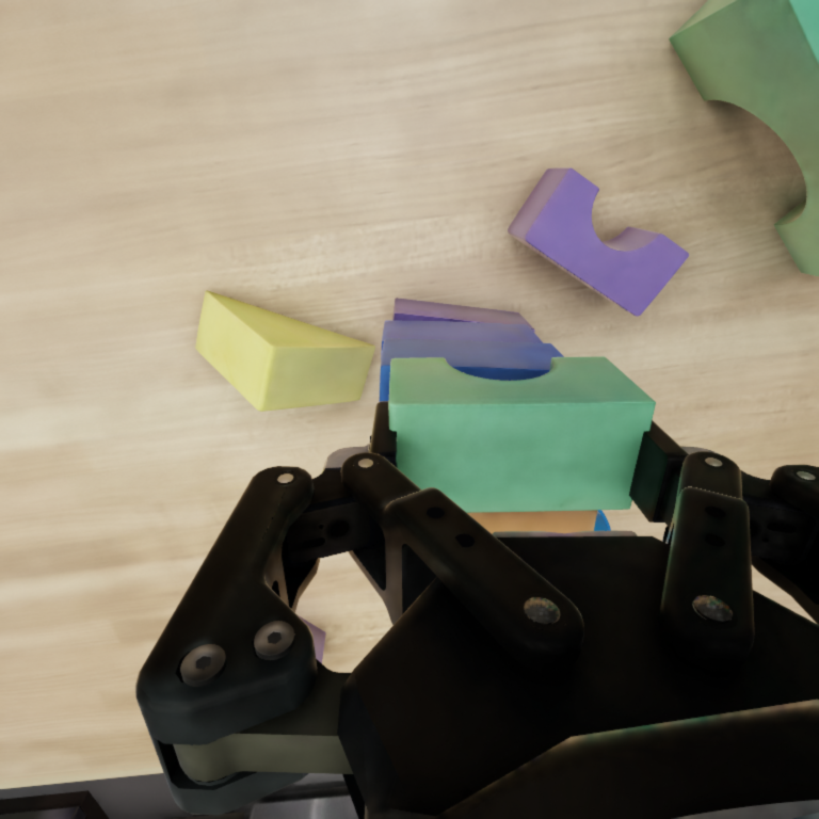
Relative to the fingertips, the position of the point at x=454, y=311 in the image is higher.
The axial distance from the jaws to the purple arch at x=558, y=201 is 9.5 centimeters.
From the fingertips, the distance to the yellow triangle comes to 12.8 centimeters.
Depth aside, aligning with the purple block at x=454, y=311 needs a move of 0.4 centimeters to the left and 1.0 centimeters up.
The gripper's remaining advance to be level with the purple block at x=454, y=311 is 11.2 centimeters.
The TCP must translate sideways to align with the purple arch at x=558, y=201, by 4.0 centimeters to the right.
